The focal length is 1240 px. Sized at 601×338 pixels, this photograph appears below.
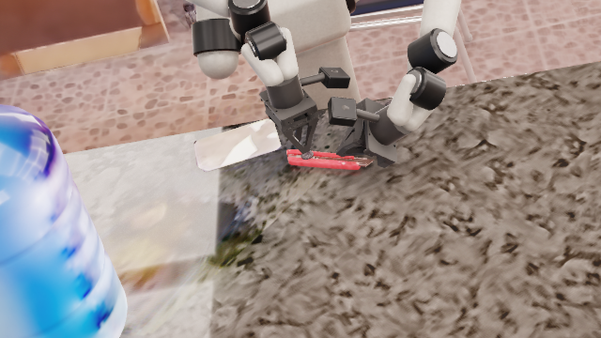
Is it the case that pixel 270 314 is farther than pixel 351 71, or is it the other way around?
pixel 351 71

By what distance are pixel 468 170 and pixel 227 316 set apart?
46.3 centimetres

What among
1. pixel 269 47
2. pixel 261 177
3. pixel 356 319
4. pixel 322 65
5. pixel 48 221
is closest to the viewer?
pixel 48 221

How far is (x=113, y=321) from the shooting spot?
185.0cm

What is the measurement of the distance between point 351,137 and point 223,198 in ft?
0.840

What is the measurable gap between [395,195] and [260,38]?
33.5 centimetres

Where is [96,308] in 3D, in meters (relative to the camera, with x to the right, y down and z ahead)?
(-0.298, 0.203, 1.809)

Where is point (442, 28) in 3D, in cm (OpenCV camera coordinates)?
(22.7, -22.4, 198.3)

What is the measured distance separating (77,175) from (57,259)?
55.7cm

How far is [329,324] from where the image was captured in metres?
1.820

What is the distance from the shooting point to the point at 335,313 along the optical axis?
183.5 cm

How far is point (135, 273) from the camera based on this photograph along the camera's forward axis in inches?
79.19

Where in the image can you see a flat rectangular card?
(246, 136)

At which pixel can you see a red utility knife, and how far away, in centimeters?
[317, 161], 210.8 centimeters

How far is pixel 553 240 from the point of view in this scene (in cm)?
184.6

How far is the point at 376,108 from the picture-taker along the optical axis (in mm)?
2030

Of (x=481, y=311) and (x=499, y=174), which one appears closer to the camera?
(x=481, y=311)

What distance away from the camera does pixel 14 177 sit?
164.5 centimetres

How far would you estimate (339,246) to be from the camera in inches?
76.66
